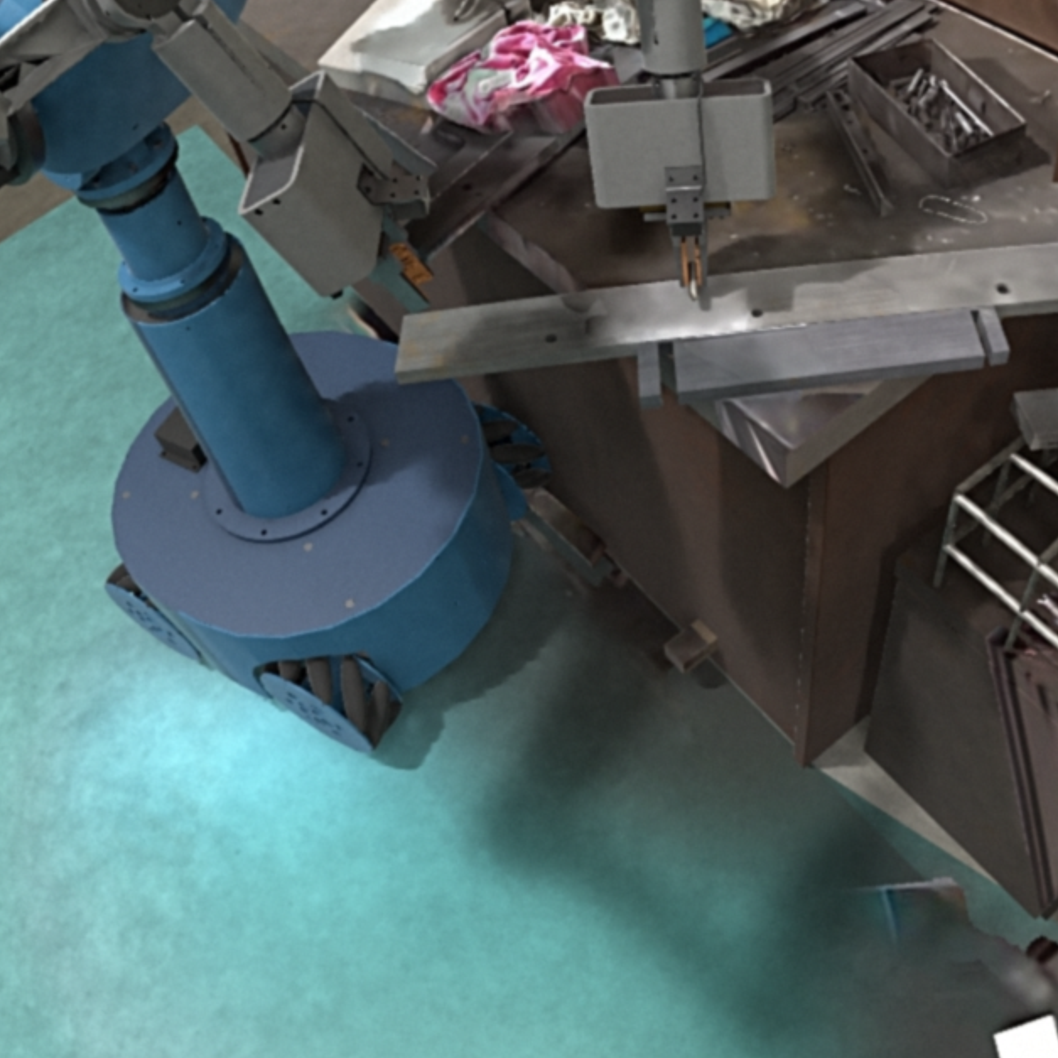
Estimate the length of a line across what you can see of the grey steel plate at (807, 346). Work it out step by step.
Real size ≈ 29.0 cm
Edge pixels: (637, 376), (1002, 332)
Size in pixels = √((1002 − 637)² + (376 − 332)²) = 368 px
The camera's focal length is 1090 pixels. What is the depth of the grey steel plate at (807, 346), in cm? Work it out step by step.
Depth = focal length × real size ÷ size in pixels = 1090 × 29.0 ÷ 368 = 85.9 cm
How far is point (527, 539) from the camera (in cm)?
169.2
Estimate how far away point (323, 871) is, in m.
1.40
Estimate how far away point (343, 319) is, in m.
2.07
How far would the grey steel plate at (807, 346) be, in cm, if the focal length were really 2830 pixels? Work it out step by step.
Depth = focal length × real size ÷ size in pixels = 2830 × 29.0 ÷ 368 = 223.0 cm
